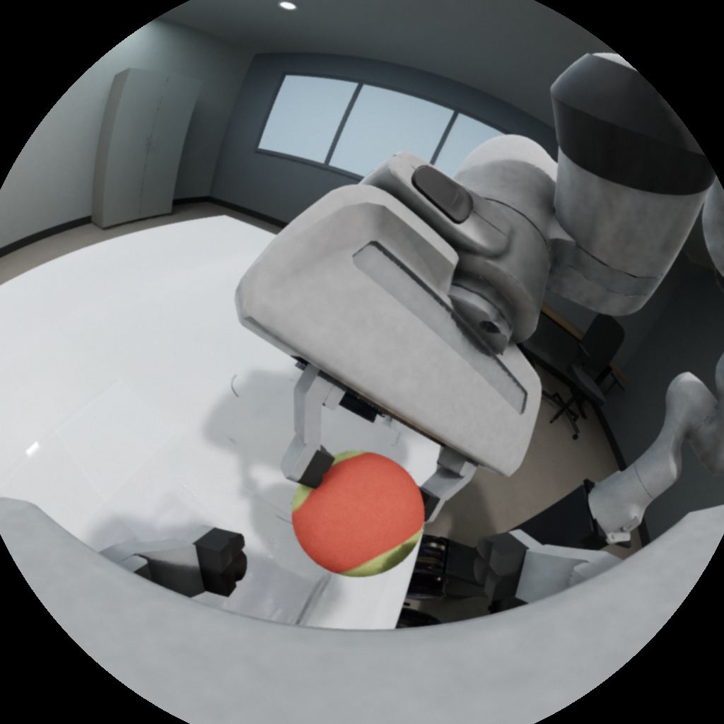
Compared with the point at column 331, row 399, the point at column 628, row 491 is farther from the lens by 10 in.
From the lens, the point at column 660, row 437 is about 13 in away.
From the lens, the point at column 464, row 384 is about 5 in away.
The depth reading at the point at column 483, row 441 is 5 in.
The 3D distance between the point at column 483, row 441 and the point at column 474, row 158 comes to 7 in.
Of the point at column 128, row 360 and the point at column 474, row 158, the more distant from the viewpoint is the point at column 128, row 360.
